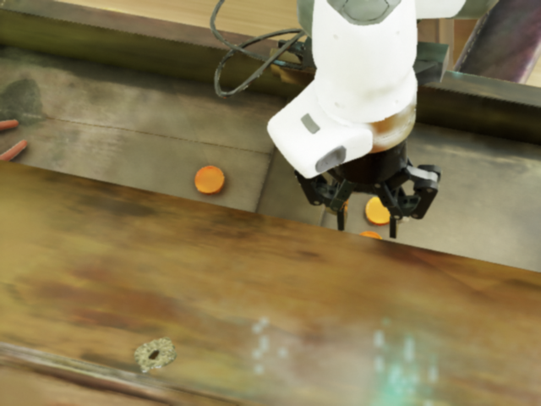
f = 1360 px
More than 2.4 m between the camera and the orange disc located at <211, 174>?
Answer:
no
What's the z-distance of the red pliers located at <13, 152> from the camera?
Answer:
1.49 m
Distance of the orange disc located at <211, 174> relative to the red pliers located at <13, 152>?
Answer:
0.22 m
